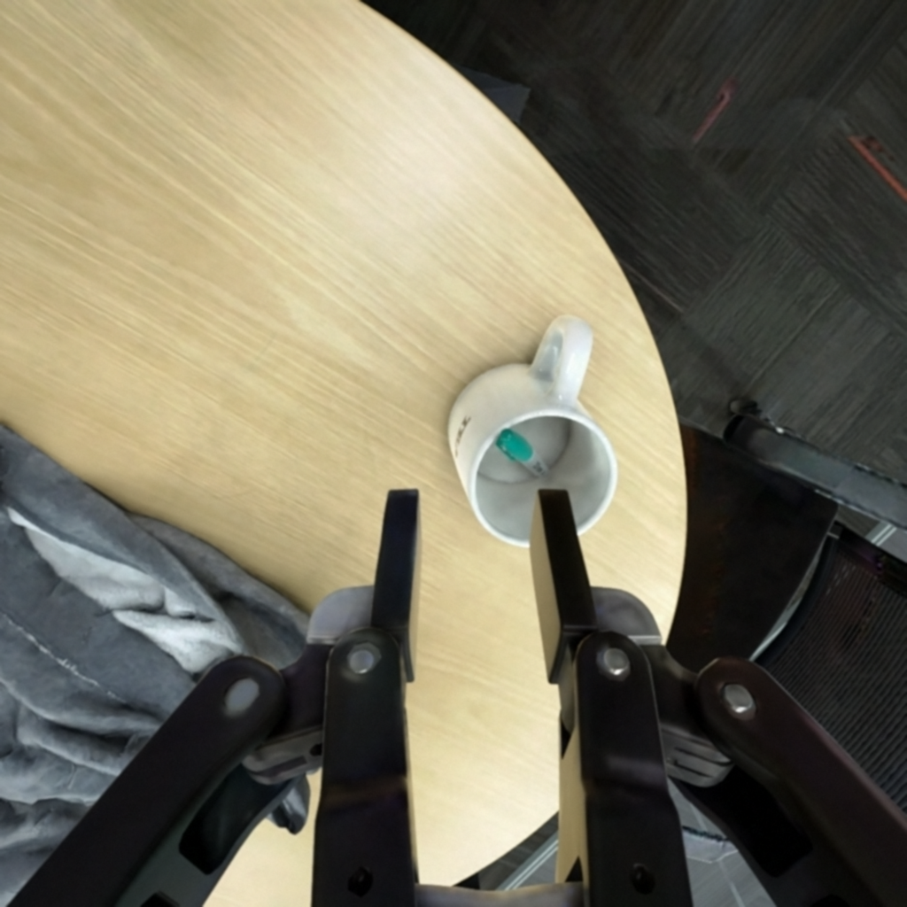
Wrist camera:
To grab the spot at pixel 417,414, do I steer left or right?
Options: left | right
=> left
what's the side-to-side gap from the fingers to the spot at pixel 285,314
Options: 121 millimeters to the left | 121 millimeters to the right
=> 121 millimeters to the left
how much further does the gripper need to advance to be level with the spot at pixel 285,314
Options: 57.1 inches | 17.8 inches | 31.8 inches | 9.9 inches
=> 9.9 inches
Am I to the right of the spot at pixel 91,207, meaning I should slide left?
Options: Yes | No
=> Yes
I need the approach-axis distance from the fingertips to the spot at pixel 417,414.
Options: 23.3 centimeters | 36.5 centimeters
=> 23.3 centimeters
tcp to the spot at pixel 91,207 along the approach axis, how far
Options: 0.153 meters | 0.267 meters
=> 0.267 meters
